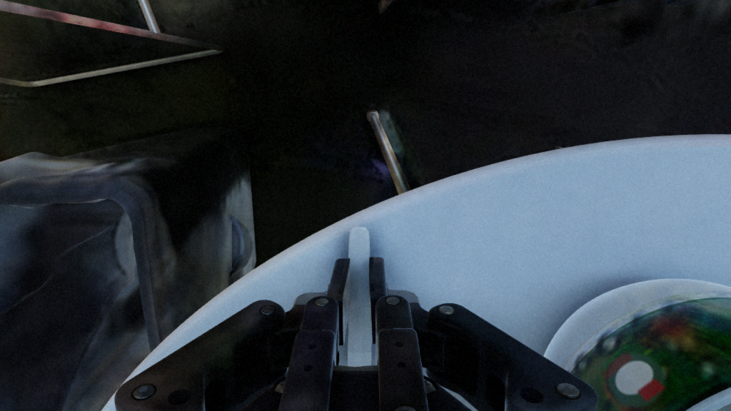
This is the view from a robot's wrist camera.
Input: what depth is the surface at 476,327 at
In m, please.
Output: The z-distance from the camera to the surface at 476,327 is 0.151 m.
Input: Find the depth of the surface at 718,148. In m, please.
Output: Measured from the camera, the surface at 718,148 is 0.205 m away.
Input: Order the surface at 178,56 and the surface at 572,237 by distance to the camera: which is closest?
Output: In the depth comparison of the surface at 178,56 and the surface at 572,237, the closer one is the surface at 572,237.
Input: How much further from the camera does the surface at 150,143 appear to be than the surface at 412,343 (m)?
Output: In this image, the surface at 150,143 is behind the surface at 412,343 by roughly 0.754 m.
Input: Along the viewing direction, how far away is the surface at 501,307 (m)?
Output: Measured from the camera, the surface at 501,307 is 0.226 m away.
